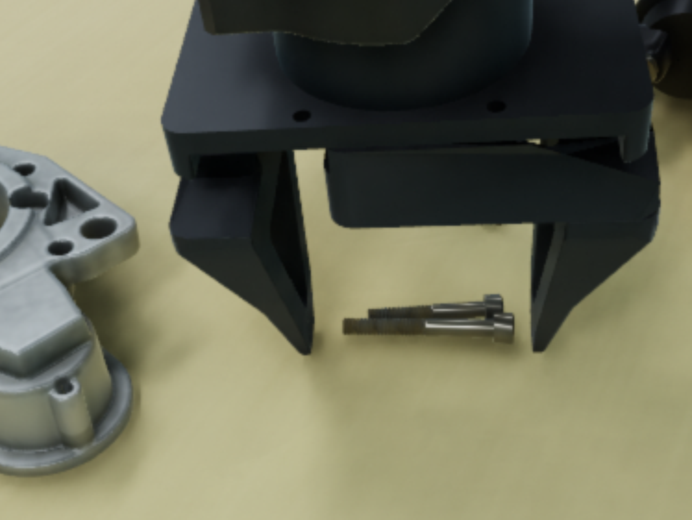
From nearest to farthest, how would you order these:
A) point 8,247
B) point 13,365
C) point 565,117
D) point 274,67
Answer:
point 565,117 < point 274,67 < point 13,365 < point 8,247

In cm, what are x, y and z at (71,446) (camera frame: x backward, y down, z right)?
(-28.7, 5.0, -7.3)

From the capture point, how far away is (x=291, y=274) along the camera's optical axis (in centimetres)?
31.4

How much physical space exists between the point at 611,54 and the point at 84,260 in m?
0.152

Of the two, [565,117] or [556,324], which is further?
[556,324]

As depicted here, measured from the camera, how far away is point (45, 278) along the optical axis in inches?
11.71

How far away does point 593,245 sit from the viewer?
248mm

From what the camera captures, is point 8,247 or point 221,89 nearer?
point 221,89

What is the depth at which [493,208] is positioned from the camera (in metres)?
0.242

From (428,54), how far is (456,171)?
0.027 metres

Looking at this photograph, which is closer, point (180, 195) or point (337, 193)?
point (337, 193)

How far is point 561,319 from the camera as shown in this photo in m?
0.288

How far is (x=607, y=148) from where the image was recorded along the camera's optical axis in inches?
9.46

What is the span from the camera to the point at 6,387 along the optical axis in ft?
0.907

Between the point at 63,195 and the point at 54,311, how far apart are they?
0.063 m

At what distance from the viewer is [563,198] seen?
24.0 centimetres

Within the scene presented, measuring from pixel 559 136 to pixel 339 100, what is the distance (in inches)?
1.80

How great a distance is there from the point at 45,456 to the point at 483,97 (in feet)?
0.487

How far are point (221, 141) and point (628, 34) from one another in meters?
0.090

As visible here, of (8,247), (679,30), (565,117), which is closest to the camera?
(565,117)

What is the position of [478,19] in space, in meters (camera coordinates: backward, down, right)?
(-0.221, -0.047, 0.026)

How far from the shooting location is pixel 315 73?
0.762 ft

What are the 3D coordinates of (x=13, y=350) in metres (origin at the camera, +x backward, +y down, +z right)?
(-0.275, 0.023, -0.085)
